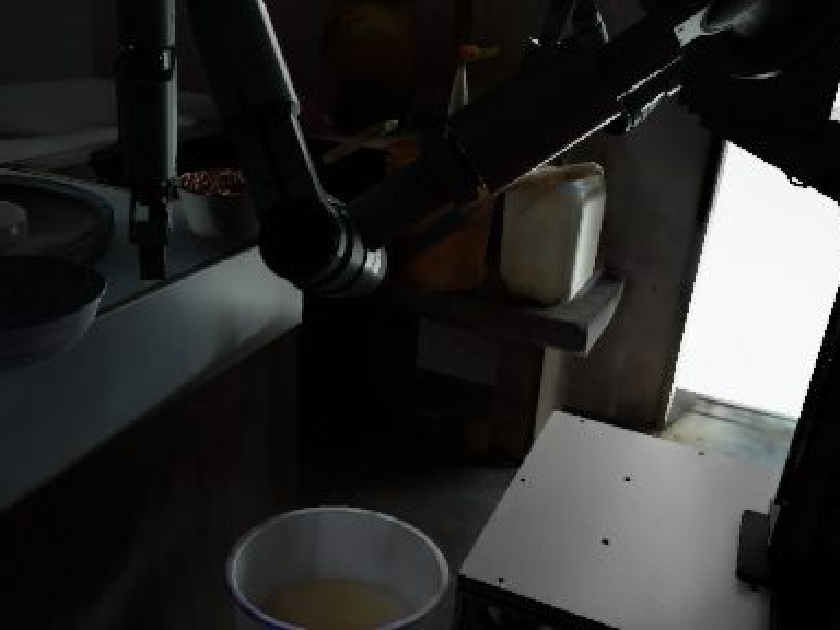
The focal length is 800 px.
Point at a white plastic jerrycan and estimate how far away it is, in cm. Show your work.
Location: (552, 252)
Edges: (546, 301), (556, 186)
Apparent size = sqrt((556 - 546)**2 + (301 - 186)**2) = 115 px
Actual size ~ 27.7 cm
Distance = focal length * actual size / apparent size = 800 * 27.7 / 115 = 192.7 cm
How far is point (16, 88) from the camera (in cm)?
232.0
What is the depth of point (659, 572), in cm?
116.9
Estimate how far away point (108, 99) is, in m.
2.286
